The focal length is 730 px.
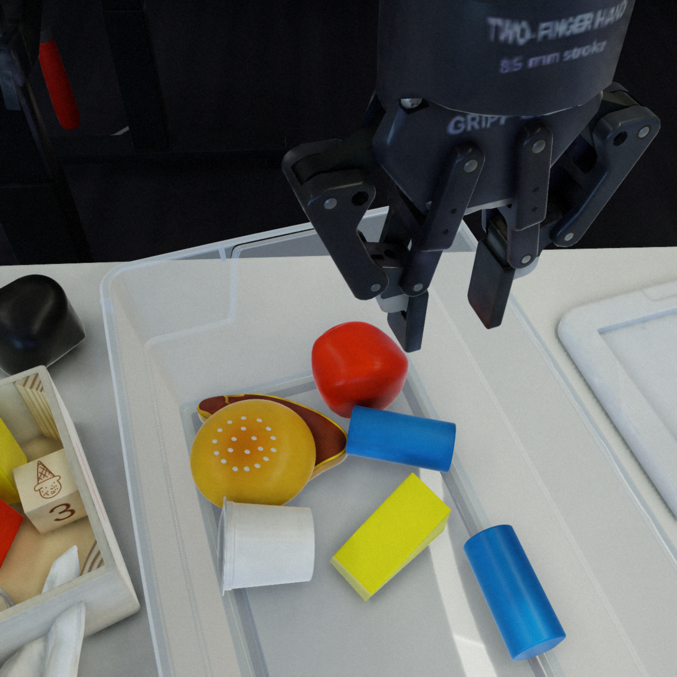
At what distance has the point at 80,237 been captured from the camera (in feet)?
2.872

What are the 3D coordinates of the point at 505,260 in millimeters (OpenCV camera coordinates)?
(68, -32, 295)

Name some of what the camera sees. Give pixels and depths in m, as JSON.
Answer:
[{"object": "yellow block", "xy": [424, 520], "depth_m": 0.391}, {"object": "red rounded toy", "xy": [346, 378], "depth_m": 0.420}, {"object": "white cup", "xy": [250, 544], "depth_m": 0.359}, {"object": "orange toy bun", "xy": [239, 468], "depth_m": 0.398}, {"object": "blue cylinder", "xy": [413, 432], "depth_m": 0.414}]

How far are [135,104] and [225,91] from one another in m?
0.439

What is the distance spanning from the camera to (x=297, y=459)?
405mm

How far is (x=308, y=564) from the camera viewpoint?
0.367 m

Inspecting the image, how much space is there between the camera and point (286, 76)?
6.651ft

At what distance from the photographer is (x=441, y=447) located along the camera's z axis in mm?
411

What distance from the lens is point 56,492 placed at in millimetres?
388

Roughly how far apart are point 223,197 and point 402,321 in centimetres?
147.3

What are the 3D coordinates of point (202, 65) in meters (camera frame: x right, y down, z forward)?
(-0.383, -0.771, 2.052)

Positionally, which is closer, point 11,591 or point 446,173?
point 446,173

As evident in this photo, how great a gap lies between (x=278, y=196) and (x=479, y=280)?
1445 mm

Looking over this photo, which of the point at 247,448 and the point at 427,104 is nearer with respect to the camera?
the point at 427,104

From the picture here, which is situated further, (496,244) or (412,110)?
(496,244)

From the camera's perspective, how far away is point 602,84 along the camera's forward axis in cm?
21.1

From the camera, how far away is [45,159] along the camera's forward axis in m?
0.615

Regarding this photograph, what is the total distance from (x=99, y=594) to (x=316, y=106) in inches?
69.43
